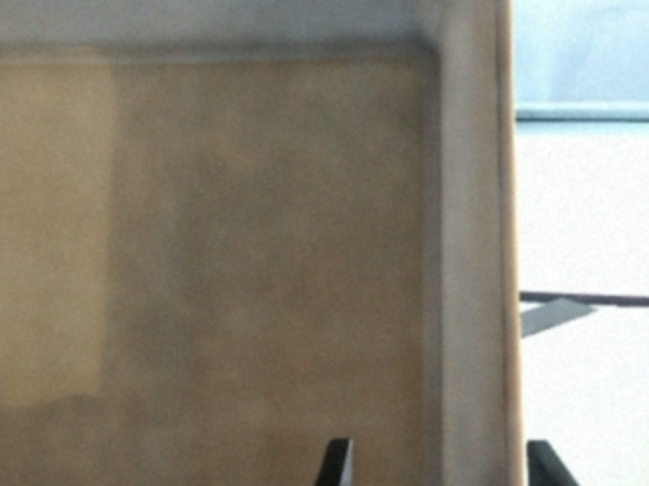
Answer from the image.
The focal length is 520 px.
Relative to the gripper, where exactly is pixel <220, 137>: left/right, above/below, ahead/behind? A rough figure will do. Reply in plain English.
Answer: 11 centimeters left, 12 centimeters up and 13 centimeters forward to reach pixel <220, 137>.
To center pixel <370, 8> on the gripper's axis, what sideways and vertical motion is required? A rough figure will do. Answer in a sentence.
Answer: In the gripper's own frame, pointing the fingers straight at pixel <370, 8> calls for a shift of 2 centimeters left and 18 centimeters up.
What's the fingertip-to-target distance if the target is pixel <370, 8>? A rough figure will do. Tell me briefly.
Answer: roughly 20 centimeters
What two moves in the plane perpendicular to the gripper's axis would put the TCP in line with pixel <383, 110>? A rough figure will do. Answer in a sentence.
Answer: The in-plane displacement from the gripper axis to pixel <383, 110> amounts to 2 centimeters left and 14 centimeters up.
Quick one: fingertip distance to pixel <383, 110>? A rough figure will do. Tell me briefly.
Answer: About 18 centimeters.
